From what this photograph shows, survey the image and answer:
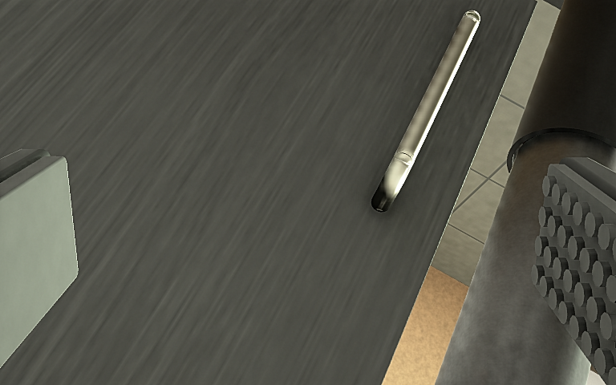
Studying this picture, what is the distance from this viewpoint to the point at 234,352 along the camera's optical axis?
0.277m

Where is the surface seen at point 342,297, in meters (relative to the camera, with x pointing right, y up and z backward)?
(0.016, -0.049, -0.298)

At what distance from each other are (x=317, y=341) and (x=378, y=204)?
0.247 ft

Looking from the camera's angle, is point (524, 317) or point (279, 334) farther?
point (524, 317)

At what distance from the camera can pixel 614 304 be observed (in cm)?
7.5

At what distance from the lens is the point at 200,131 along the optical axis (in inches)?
12.97

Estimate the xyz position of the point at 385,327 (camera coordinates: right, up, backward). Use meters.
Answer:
(0.036, -0.062, -0.294)

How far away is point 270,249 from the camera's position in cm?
30.3

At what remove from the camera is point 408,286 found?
30.6 centimetres

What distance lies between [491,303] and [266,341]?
1.357 ft

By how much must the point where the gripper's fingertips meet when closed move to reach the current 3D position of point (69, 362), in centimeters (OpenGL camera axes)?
(-9.8, -6.9, -15.2)

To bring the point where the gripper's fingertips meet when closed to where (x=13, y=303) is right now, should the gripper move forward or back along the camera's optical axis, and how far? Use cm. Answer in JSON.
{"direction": "back", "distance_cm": 3.1}

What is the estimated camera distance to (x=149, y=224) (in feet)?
0.983

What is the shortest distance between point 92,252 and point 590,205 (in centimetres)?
24.7

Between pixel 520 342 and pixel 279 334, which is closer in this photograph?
pixel 279 334

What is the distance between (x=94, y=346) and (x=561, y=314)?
224 millimetres

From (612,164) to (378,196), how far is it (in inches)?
20.24

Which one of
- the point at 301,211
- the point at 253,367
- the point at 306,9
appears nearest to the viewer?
the point at 253,367

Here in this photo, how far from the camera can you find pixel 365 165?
1.101 feet

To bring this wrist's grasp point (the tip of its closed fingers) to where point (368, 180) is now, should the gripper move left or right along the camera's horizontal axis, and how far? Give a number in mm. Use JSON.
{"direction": "right", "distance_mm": 32}

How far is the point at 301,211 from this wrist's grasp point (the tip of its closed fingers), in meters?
0.204

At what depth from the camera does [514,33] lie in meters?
0.403

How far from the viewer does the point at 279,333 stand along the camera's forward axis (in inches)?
11.20

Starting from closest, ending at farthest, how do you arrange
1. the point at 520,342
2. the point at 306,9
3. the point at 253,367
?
the point at 253,367 → the point at 306,9 → the point at 520,342

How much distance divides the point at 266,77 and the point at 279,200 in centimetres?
7.7

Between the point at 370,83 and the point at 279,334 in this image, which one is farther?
the point at 370,83

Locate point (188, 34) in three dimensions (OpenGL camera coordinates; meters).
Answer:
(-0.067, 0.089, -0.359)
